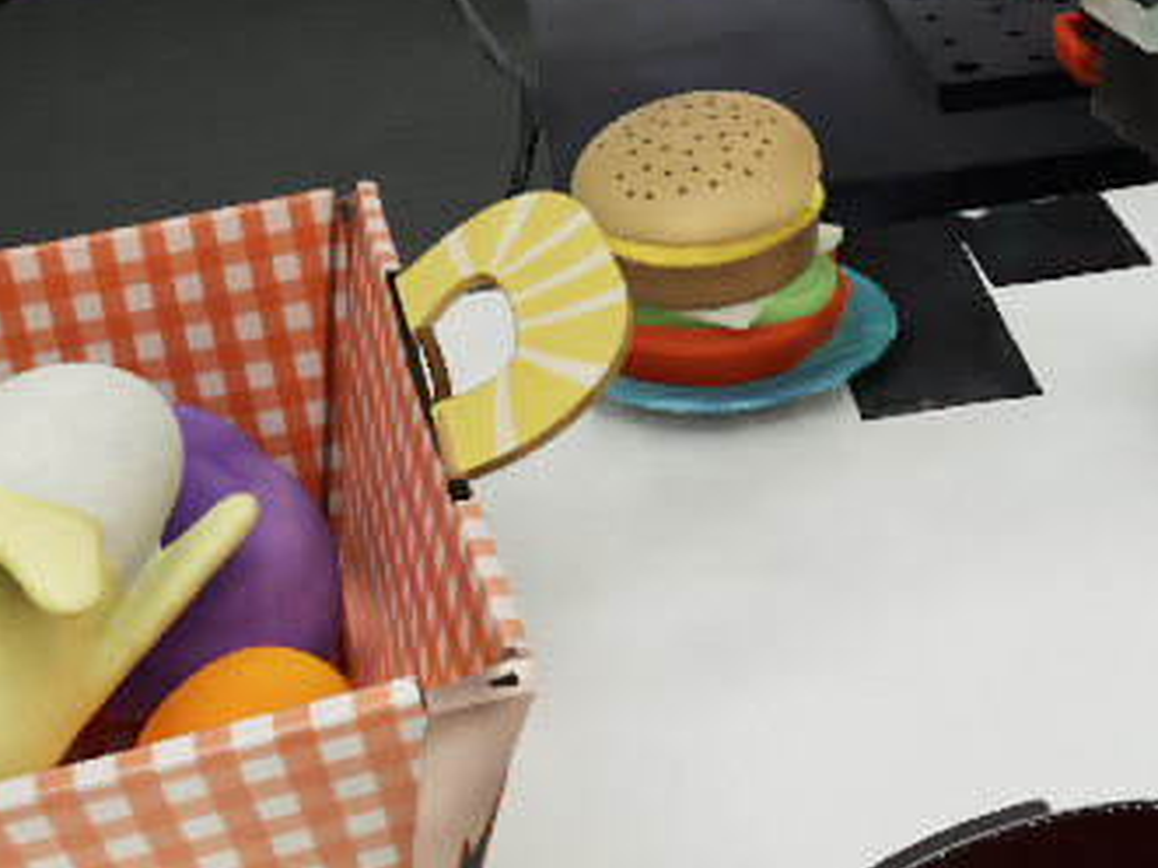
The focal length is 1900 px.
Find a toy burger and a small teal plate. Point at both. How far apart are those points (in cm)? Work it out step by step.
Toy burger: at (690, 145), depth ≈ 50.4 cm
Small teal plate: at (837, 358), depth ≈ 51.9 cm
Difference in the image plane ≈ 7.0 cm
Depth difference = 51.9 - 50.4 = 1.5 cm
Straight-line distance = √(difference in the image plane² + depth difference²) = √(7.0² + 1.5²) = 7.2 cm
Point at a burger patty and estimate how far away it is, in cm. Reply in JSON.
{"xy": [746, 271], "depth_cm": 49.9}
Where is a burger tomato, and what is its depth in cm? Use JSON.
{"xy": [648, 344], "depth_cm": 50.6}
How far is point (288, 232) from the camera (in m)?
0.417
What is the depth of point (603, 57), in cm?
74.6
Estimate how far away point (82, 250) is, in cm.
40.7
